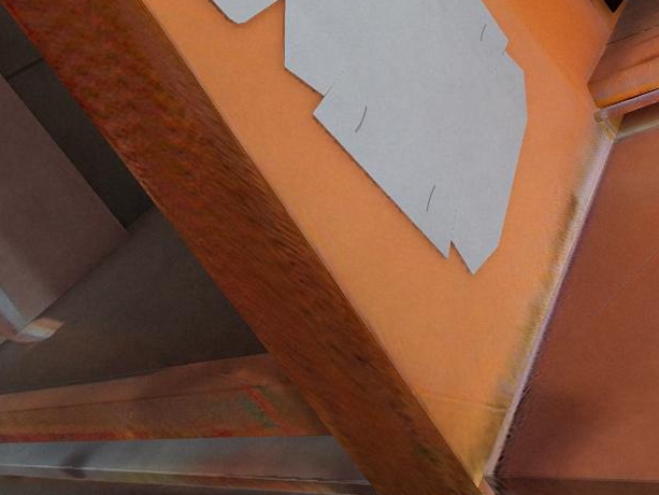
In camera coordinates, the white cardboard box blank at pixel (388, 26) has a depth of thirty-five centimetres.
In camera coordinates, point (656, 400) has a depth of thirty-one centimetres.
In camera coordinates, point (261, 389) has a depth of thirty-eight centimetres.
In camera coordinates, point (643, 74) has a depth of fifty-one centimetres.
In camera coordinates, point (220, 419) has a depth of forty-three centimetres.
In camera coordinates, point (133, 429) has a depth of fifty-one centimetres.
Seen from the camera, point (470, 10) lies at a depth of forty-two centimetres.
